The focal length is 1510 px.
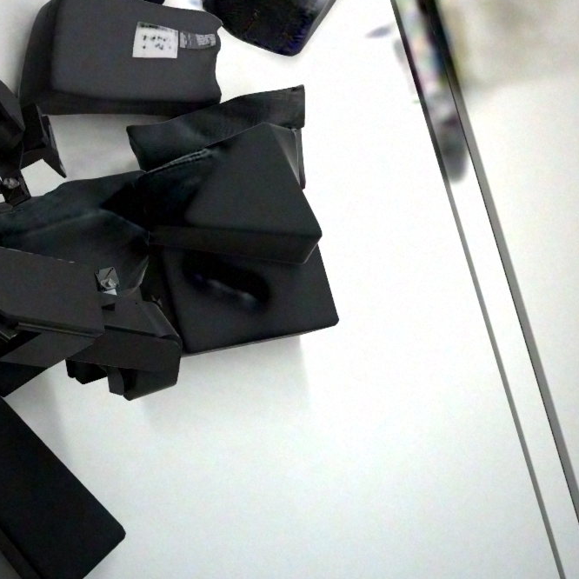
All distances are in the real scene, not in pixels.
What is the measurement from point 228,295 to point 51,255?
0.26 m

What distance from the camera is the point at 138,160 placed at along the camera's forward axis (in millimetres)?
1983

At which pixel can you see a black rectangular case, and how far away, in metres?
(57, 540), 1.887 metres

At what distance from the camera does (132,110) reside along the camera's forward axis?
207.6cm

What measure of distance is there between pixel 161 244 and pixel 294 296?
0.669 ft

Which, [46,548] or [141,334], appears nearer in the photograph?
[141,334]

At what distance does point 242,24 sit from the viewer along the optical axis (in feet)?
7.17

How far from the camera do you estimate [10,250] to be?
152.1 centimetres

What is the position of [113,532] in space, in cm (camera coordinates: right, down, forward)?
(-22.4, 30.9, 191.8)

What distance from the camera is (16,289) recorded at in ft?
4.93

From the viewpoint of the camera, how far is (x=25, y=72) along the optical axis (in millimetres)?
2015

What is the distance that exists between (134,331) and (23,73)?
0.53 meters

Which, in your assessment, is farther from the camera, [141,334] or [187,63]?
[187,63]

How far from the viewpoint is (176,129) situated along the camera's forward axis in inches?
77.49

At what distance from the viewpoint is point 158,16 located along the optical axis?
6.708 ft

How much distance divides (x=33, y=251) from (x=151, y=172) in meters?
0.18

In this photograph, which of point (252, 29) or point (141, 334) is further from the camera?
point (252, 29)

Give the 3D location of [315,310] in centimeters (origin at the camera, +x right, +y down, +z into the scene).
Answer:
(3.5, 2.9, 205.6)
